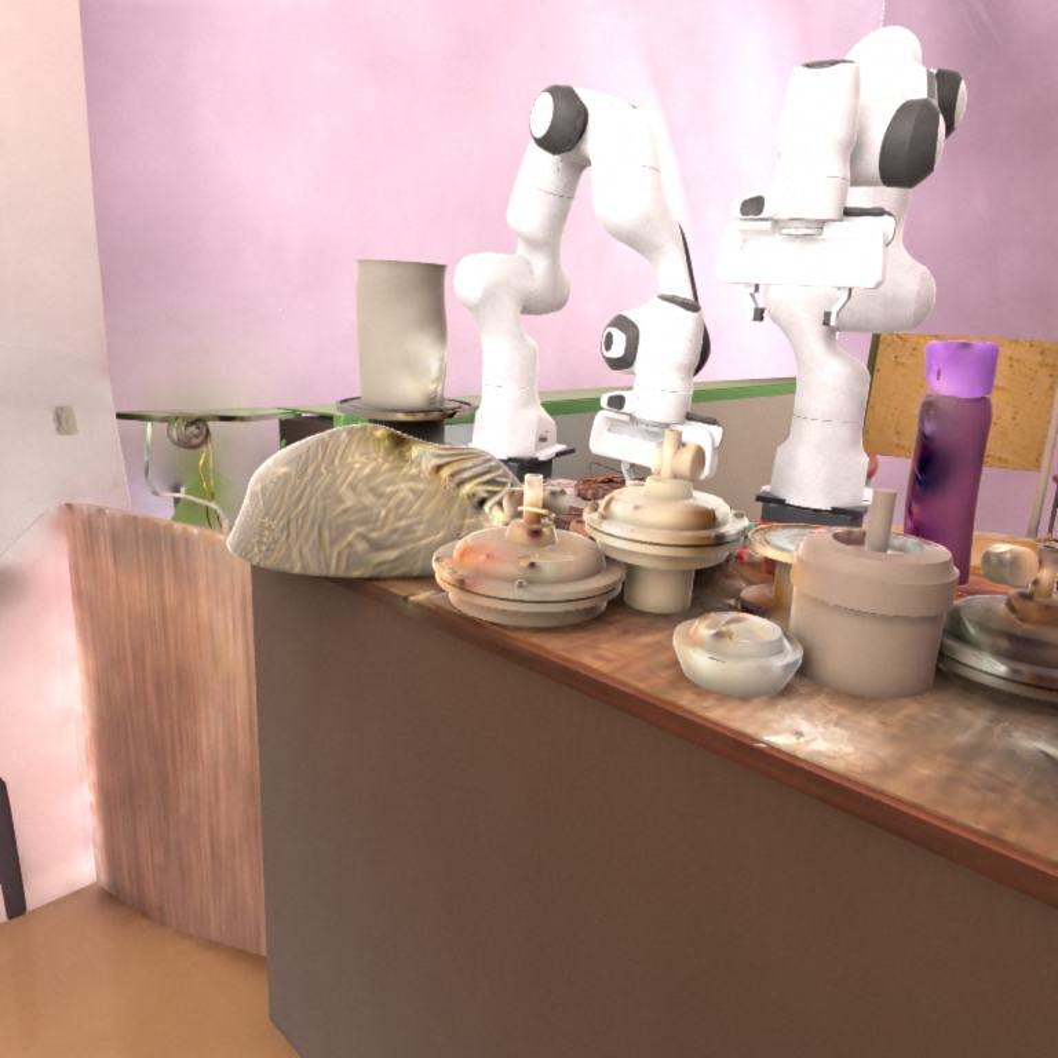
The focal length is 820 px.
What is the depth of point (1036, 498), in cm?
230.8
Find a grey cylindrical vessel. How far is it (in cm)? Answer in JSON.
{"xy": [390, 323], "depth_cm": 92.7}
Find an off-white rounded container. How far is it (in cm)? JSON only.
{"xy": [711, 657], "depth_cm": 63.4}
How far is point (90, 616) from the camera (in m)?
1.352
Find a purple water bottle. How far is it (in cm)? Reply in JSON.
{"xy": [934, 470], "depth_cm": 91.3}
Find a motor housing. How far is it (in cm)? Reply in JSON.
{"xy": [887, 626], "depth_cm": 63.6}
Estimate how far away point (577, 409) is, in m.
2.138
